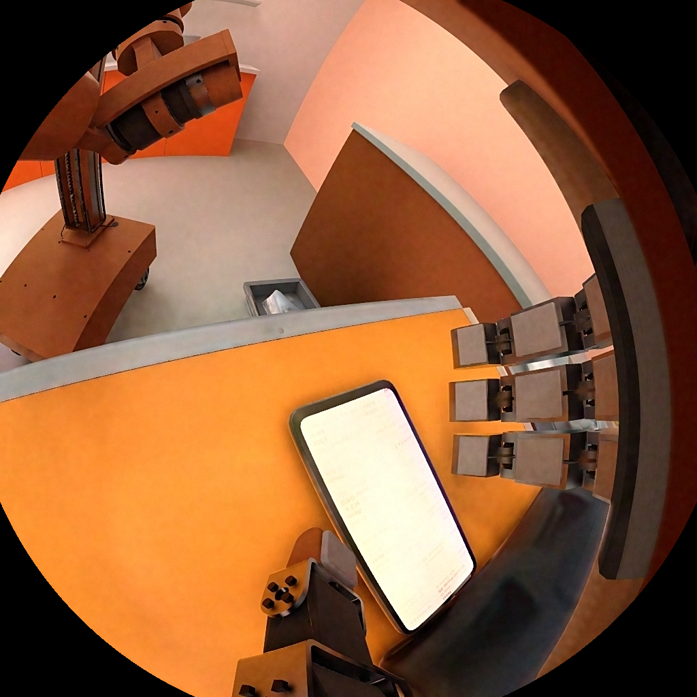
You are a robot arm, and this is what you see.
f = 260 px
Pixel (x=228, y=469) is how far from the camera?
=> 11.6 cm
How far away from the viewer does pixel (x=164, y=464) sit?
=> 10.0 cm
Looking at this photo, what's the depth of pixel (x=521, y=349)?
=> 13.4 cm
